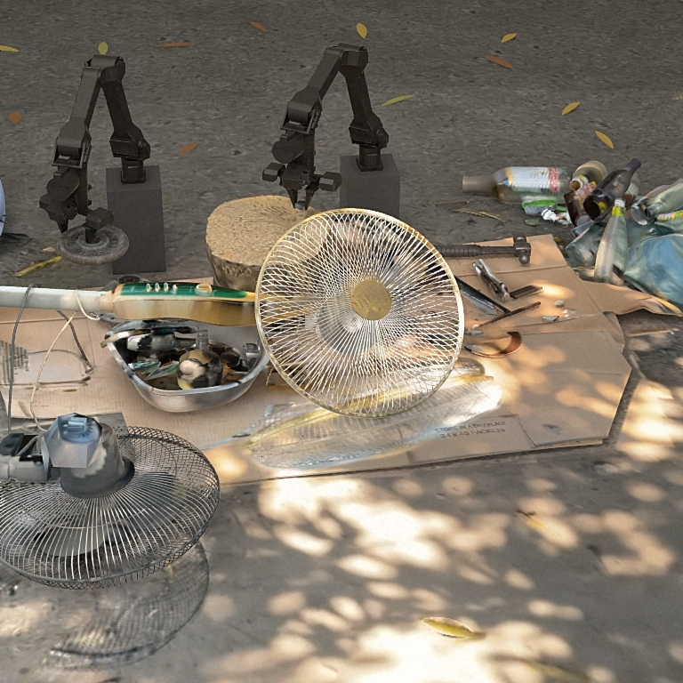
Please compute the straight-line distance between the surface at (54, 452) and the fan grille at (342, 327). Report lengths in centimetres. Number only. 87
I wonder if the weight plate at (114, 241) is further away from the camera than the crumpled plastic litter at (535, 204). no
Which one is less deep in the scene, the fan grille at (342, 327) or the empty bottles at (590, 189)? fan grille
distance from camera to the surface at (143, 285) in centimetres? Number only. 373
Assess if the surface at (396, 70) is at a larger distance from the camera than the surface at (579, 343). yes
